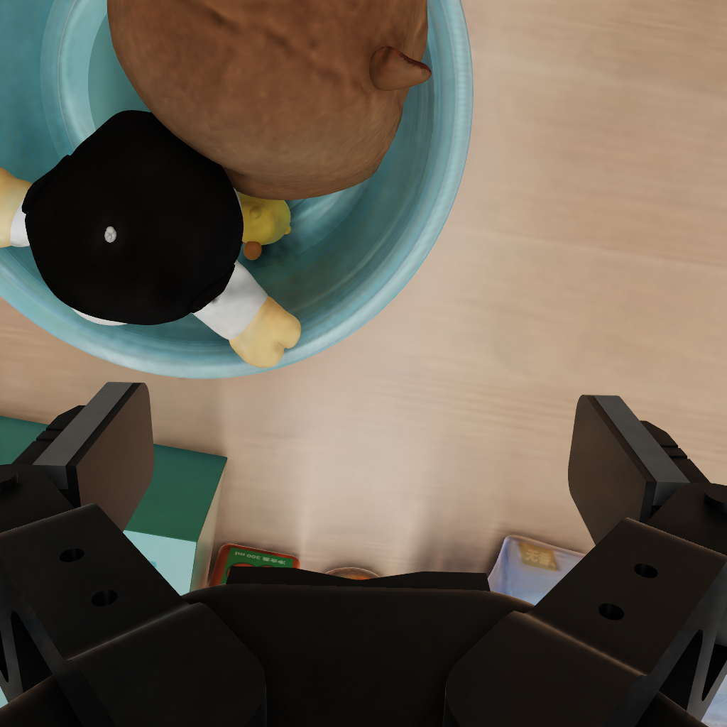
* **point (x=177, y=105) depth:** 22.2 centimeters
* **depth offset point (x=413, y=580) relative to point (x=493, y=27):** -29.0 centimeters
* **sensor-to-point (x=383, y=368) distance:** 44.8 centimeters
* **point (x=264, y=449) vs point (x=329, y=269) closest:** Point (x=329, y=269)
